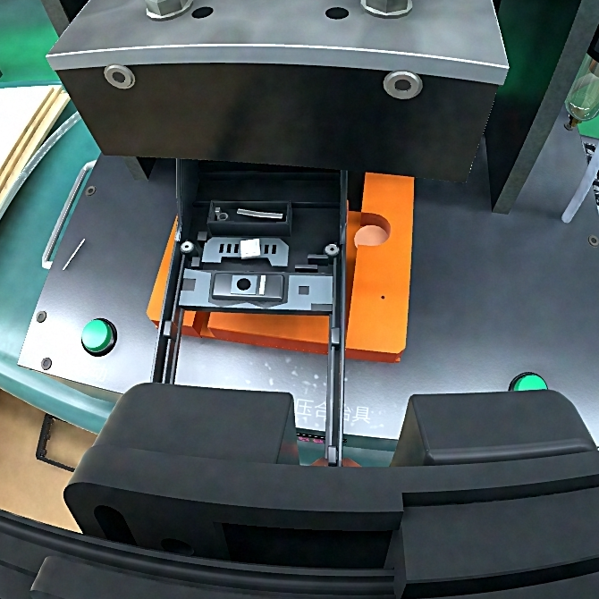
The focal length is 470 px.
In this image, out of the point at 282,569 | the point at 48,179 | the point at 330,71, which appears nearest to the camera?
the point at 282,569

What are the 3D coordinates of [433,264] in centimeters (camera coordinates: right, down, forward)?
(7.0, -1.8, 23.6)

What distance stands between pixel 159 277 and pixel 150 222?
0.051 m

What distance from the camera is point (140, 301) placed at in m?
0.240

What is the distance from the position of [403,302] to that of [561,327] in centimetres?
8.9

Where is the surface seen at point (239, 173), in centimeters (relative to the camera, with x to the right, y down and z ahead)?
(-2.7, -5.6, 20.2)

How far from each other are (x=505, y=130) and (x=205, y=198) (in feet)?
0.527

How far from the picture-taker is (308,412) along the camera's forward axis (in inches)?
8.34

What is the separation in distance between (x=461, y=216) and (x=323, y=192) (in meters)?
0.092

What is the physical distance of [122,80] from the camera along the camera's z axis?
0.117 meters

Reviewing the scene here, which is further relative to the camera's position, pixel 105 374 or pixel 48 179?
pixel 48 179

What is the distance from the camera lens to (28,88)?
1.397 ft

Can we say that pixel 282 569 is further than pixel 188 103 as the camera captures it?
No

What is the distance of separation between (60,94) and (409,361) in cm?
45.8

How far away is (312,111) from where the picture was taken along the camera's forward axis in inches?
4.76

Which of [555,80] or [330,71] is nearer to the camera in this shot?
[330,71]

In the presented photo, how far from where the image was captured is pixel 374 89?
0.110m

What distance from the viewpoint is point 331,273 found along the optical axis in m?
0.183

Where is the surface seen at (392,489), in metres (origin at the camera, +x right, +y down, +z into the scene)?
(0.008, 0.016, 0.037)

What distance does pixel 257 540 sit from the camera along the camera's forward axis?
4.2cm

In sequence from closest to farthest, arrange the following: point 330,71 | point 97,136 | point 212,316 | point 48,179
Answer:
point 330,71 < point 97,136 < point 212,316 < point 48,179

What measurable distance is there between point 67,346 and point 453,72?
0.741ft

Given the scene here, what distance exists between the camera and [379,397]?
0.695 feet
